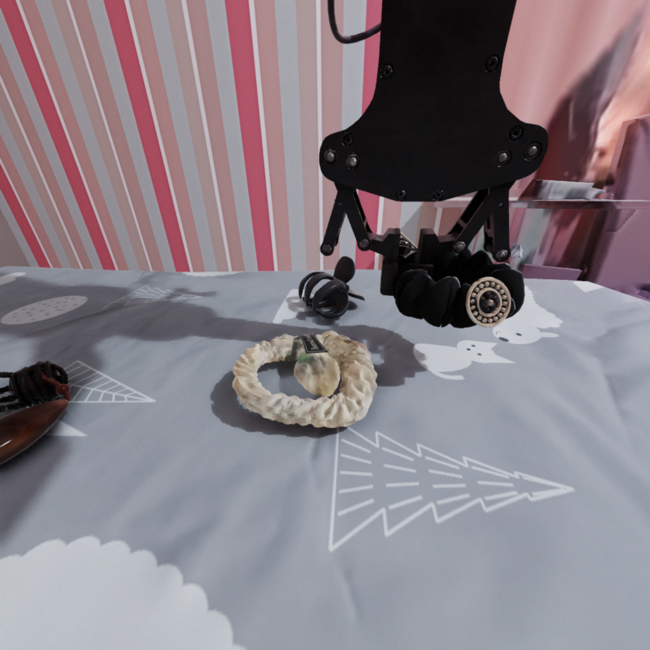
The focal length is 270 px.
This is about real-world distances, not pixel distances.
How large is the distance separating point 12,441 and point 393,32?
0.214m

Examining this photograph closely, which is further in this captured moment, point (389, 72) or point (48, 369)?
point (48, 369)

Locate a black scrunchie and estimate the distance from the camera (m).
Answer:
[447, 299], 0.123 m

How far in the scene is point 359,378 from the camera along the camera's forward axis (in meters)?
0.128

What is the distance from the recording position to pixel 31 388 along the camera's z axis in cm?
13.5

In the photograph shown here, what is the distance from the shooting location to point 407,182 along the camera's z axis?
121 mm

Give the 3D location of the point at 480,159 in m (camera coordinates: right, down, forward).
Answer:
(0.063, -0.067, 0.112)

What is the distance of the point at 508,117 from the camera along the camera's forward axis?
10.3 cm

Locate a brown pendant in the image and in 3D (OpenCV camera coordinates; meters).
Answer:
(13,438), at (-0.127, 0.047, 0.112)

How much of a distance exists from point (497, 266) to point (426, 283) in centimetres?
4.0

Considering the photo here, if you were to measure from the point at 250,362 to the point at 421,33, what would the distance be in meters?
0.144

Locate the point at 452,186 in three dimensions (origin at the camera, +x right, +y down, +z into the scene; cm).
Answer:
(5.5, -6.0, 11.8)

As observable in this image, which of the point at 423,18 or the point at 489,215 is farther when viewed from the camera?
the point at 489,215

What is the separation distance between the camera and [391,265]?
145 millimetres

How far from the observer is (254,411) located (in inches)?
4.75

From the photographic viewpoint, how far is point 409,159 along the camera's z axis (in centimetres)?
11.6

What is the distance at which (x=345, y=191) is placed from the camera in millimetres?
130

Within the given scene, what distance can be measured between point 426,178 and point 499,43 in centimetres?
4.4
